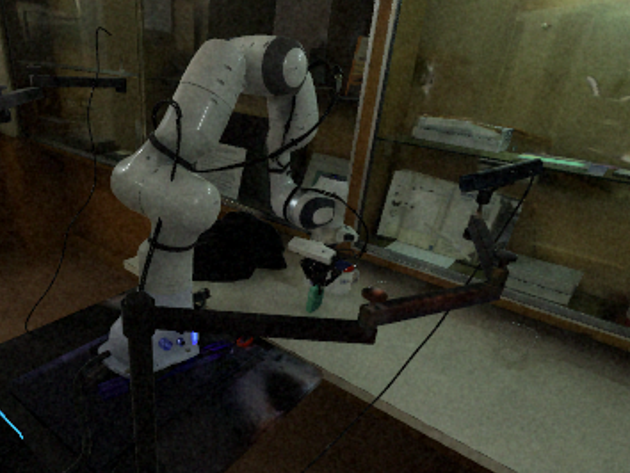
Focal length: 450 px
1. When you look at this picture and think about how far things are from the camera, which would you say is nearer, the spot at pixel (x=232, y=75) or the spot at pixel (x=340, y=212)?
spot at pixel (x=232, y=75)
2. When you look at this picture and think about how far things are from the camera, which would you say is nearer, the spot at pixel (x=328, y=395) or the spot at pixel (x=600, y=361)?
spot at pixel (x=600, y=361)
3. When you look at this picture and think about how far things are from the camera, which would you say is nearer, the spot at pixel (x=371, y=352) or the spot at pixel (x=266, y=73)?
spot at pixel (x=266, y=73)
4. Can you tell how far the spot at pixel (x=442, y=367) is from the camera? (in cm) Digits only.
121
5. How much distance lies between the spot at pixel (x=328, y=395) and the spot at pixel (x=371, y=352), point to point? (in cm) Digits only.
105
